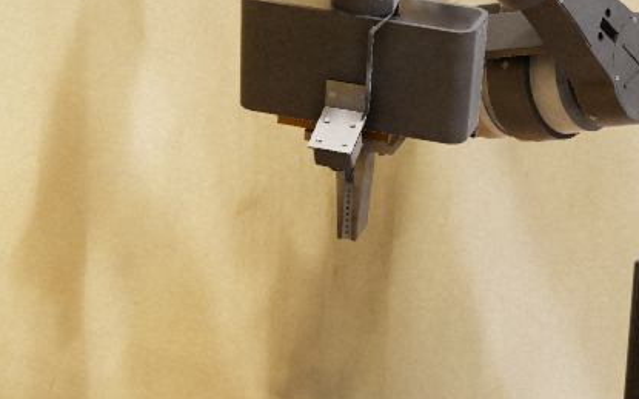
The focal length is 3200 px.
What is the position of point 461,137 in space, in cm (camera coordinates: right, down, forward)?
(8.5, -3.7, 191.0)

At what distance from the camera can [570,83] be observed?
6.876 feet

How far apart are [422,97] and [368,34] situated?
0.167 ft

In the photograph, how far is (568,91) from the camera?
2.10 metres

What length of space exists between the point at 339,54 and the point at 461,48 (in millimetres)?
76

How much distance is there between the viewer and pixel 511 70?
2110 mm

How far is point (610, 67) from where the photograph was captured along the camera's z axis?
2067mm

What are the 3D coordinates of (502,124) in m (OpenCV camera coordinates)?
(0.122, -0.050, 2.132)

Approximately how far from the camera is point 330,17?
190.1cm

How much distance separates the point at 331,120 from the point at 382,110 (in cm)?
3.1

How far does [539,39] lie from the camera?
2.08 metres

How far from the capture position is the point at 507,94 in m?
2.12

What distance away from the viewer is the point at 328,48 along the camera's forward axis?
1.91 meters

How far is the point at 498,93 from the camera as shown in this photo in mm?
2119

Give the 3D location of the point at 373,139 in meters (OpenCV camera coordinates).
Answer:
(0.032, -0.036, 1.929)
